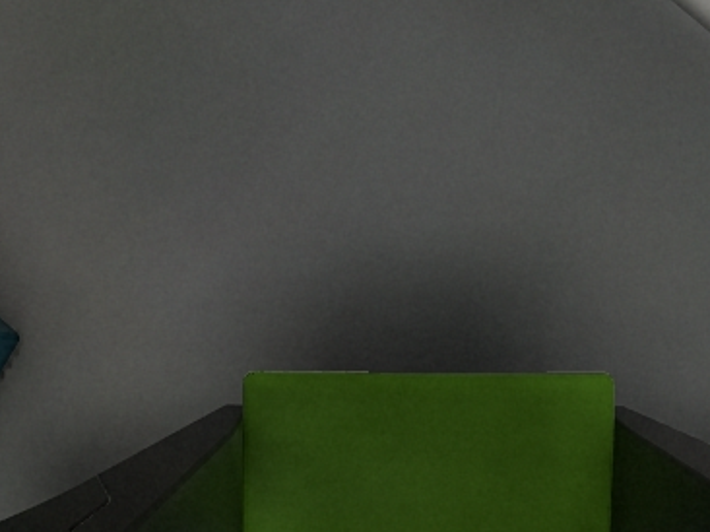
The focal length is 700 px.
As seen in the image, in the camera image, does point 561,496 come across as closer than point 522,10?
Yes

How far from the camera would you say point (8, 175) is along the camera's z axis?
16.6 cm

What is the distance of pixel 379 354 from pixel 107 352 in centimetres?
6.5

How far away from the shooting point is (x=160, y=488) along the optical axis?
71 mm

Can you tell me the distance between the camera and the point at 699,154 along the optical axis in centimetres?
16.2

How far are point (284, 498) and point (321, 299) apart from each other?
0.07 metres

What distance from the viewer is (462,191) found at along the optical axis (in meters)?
0.16

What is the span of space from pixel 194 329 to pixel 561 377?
0.09 m

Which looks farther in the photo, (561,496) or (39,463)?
(39,463)

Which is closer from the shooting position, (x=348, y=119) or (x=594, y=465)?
(x=594, y=465)

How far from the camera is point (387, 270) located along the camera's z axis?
0.16 metres

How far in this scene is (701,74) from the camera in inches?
6.51

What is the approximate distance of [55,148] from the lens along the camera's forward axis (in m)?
0.17

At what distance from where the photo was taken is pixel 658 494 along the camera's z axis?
0.267 feet

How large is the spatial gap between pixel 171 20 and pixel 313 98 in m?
0.04

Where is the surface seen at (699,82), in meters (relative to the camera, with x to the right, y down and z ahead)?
(0.090, -0.050, 0.165)

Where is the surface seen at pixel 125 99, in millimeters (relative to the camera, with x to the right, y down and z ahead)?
(-58, -43, 168)

